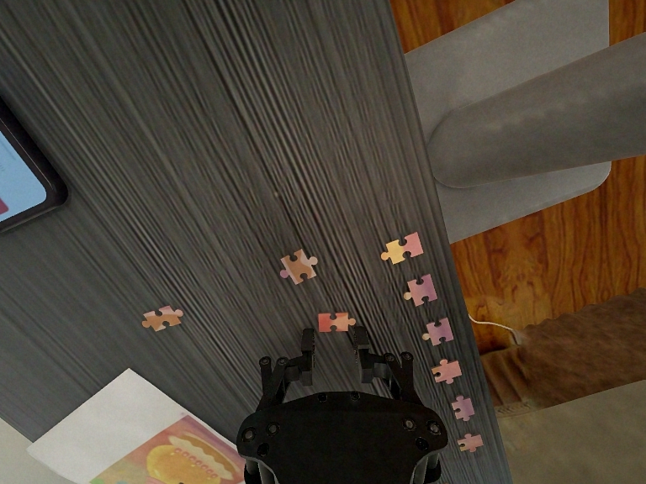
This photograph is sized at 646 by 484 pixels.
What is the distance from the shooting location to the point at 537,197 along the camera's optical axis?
603 millimetres

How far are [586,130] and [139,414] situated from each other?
648mm

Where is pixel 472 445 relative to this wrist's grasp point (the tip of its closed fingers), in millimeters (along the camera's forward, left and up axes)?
(48, -129, -116)

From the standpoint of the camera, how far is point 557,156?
0.40 meters

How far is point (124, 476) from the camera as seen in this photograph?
226mm

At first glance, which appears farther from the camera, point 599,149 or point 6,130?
point 599,149

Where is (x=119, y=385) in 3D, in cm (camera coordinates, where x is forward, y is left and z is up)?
(18.8, 16.0, -11.3)

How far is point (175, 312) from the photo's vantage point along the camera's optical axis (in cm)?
16.6

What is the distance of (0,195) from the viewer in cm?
13.0

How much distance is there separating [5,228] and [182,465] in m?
0.24

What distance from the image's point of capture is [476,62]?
1.660 ft

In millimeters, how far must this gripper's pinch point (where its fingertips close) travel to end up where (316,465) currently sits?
81

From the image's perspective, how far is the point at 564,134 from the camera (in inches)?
14.66

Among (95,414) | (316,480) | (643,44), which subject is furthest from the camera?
(643,44)

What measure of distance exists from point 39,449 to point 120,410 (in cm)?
9.5

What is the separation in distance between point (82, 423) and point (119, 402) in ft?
0.14

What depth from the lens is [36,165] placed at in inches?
4.96

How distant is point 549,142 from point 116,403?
2.119 ft

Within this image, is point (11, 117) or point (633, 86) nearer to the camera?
point (11, 117)

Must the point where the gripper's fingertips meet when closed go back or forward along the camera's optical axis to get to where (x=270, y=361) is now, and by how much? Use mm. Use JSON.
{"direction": "back", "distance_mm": 27}

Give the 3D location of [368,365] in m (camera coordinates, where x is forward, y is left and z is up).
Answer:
(0.142, -0.027, -0.074)

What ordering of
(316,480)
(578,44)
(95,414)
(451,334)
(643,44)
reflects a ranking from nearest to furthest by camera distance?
(316,480) → (451,334) → (95,414) → (643,44) → (578,44)

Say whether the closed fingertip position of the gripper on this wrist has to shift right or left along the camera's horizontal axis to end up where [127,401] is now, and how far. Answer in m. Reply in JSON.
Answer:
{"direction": "left", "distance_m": 0.167}

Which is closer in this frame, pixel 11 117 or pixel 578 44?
pixel 11 117

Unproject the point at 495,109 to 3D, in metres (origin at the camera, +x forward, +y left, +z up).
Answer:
(0.439, -0.317, 0.244)

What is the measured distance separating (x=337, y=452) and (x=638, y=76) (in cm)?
54.2

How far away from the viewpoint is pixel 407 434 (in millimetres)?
101
